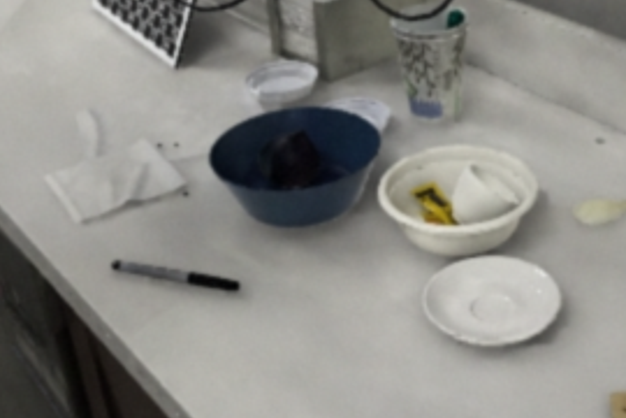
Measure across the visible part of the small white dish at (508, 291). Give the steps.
Actual span ≈ 12.1 cm
Opposite edges: (422, 300), (561, 300)
Span in the image = 561 - 422 = 139 px
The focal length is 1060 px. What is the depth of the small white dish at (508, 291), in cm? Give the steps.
Distance = focal length × actual span / span in the image = 1060 × 12.1 / 139 = 92.3 cm
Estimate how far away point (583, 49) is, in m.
1.215
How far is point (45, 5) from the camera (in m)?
1.676
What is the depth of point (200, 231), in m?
1.084
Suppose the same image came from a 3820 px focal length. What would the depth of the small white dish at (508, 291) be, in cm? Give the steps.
Distance = focal length × actual span / span in the image = 3820 × 12.1 / 139 = 332.5 cm
